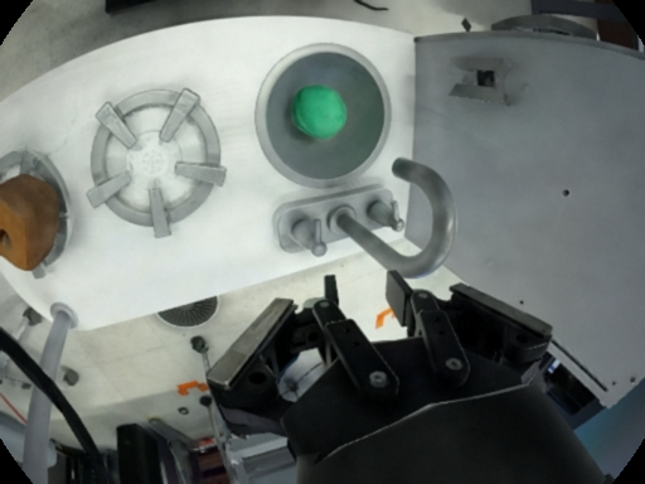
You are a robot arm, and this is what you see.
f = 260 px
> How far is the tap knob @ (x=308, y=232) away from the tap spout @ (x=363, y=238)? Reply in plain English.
Straight-line distance, the tap knob @ (x=308, y=232) to the tap spout @ (x=363, y=238): 0.057 m.
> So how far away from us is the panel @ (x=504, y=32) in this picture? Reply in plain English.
Relative to the camera, the panel @ (x=504, y=32) sits at a depth of 0.145 m.
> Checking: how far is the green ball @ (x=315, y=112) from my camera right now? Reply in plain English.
The green ball @ (x=315, y=112) has a depth from the camera of 0.251 m.
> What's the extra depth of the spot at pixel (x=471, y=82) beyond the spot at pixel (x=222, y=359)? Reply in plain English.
The range offset of the spot at pixel (x=471, y=82) beyond the spot at pixel (x=222, y=359) is 0.128 m.
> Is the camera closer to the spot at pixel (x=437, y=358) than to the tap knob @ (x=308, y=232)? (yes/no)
yes
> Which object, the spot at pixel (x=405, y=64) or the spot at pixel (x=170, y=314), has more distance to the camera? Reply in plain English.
Measured from the camera, the farther of the spot at pixel (x=405, y=64) and the spot at pixel (x=170, y=314) is the spot at pixel (x=170, y=314).
